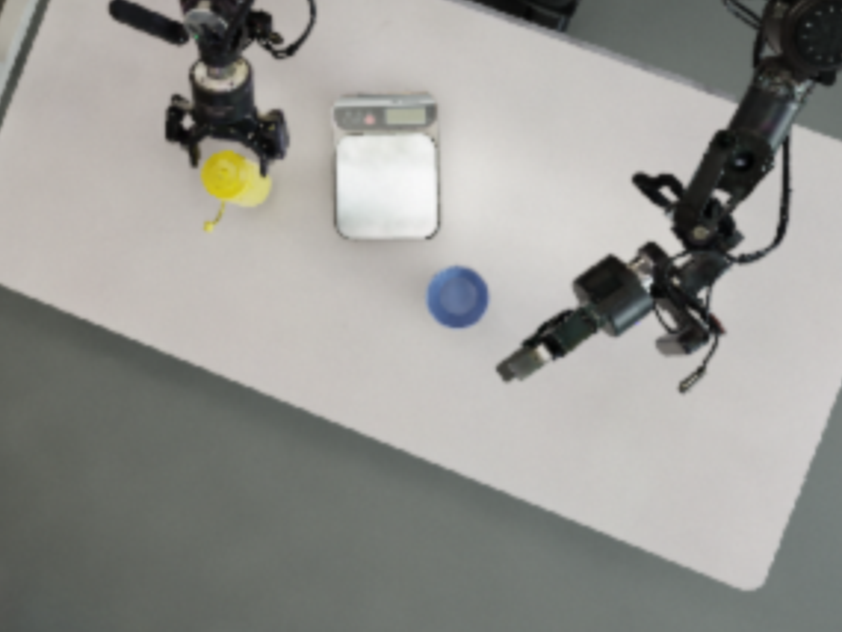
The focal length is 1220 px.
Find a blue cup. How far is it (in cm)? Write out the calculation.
Location: (450, 305)
Edges: (434, 320), (479, 274)
Size in pixels = √((479 - 434)² + (320 - 274)²) = 64 px
Actual size ≈ 8.5 cm
Distance = focal length × actual size / size in pixels = 1220 × 8.5 / 64 = 162.0 cm
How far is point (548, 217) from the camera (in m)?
1.65
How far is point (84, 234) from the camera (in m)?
1.73
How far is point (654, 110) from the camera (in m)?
1.64
